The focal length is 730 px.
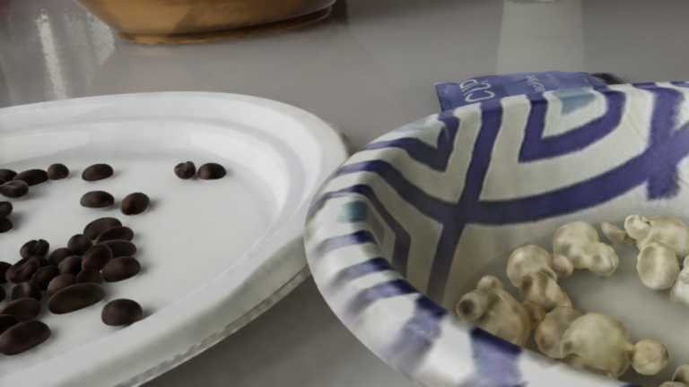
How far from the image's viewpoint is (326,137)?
8.73 inches

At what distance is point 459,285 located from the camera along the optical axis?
0.555 feet

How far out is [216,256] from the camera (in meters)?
0.198

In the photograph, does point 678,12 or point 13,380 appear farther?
point 678,12

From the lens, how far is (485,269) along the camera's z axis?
6.99 inches

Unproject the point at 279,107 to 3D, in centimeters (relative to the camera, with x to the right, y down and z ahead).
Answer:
(-2.3, -3.0, 25.7)

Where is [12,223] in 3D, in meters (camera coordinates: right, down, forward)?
(-0.105, 0.009, 0.230)

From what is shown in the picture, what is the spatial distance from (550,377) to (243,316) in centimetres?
6.9

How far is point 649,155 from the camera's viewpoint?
0.190 metres

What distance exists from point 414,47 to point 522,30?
76 mm

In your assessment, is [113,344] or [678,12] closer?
[113,344]

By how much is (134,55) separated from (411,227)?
392mm

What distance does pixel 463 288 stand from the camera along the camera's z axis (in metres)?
0.170

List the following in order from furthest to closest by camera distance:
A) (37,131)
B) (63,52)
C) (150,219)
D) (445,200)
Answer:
(63,52), (37,131), (150,219), (445,200)

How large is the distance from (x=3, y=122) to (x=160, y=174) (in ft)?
0.258

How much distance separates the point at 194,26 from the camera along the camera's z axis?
0.507 meters

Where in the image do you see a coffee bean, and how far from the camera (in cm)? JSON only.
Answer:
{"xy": [99, 201], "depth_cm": 23.4}

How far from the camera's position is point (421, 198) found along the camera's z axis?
16.7 centimetres
